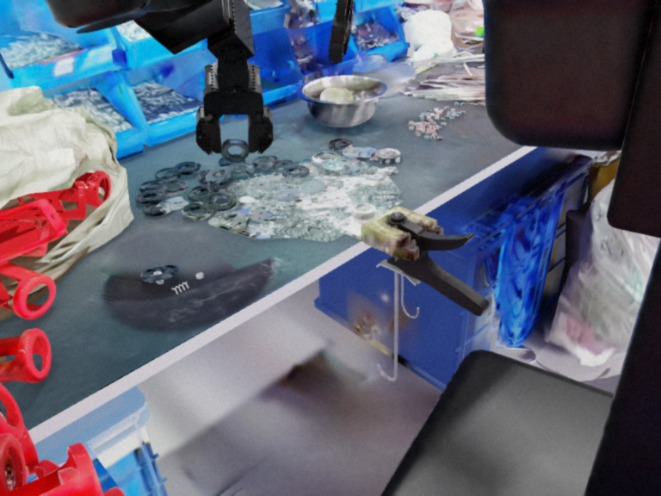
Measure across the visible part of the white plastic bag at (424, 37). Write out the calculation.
Real size ≈ 12.1 cm
Edges: (405, 39), (450, 36)
Size in the image = √((450 − 405)² + (39 − 36)²) = 45 px
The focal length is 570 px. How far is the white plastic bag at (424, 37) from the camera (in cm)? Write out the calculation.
Depth = focal length × real size ÷ size in the image = 570 × 12.1 ÷ 45 = 153.3 cm
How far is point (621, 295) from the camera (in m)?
1.132
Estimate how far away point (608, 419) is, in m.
0.552
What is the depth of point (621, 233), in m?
1.057
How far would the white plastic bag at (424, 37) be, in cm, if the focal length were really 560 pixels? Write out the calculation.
Depth = focal length × real size ÷ size in the image = 560 × 12.1 ÷ 45 = 150.6 cm
